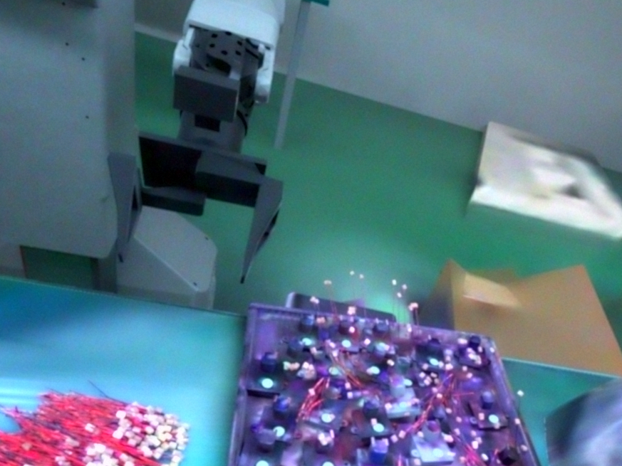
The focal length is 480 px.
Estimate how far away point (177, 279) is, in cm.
108.0
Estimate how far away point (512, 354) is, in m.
1.05
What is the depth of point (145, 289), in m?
1.08
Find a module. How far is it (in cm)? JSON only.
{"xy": [261, 380], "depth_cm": 47.8}
